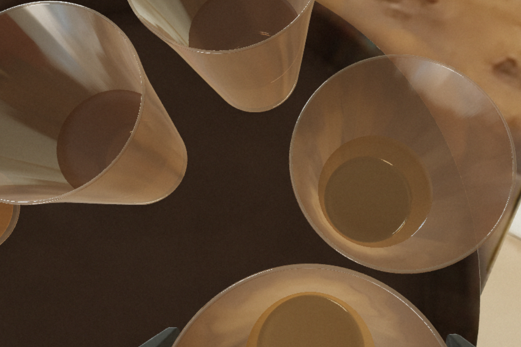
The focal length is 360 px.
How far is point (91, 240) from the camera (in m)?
0.21
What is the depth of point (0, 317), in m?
0.20
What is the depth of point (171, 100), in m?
0.22
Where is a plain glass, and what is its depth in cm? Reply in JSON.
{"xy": [410, 179], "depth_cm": 18.0}
